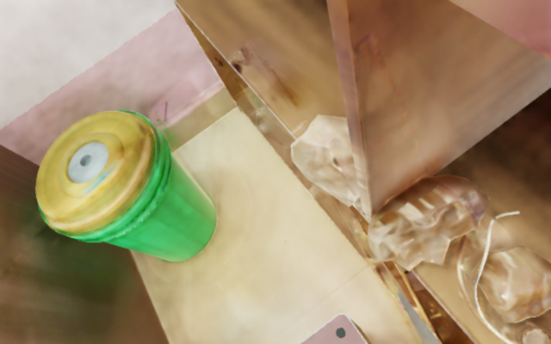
Would you say the spot at pixel column 366, row 51 or the green bin at column 161, row 215 is farther from the camera?
A. the spot at pixel column 366, row 51
B. the green bin at column 161, row 215
B. the green bin at column 161, row 215
Would you say the green container at column 70, row 196 or the spot at pixel column 452, row 58 is farther from the camera?
A. the spot at pixel column 452, row 58
B. the green container at column 70, row 196
B. the green container at column 70, row 196
Would you say the spot at pixel column 460, row 133 or the spot at pixel column 462, row 18 is farther from the camera?
A. the spot at pixel column 460, row 133
B. the spot at pixel column 462, row 18
A. the spot at pixel column 460, row 133
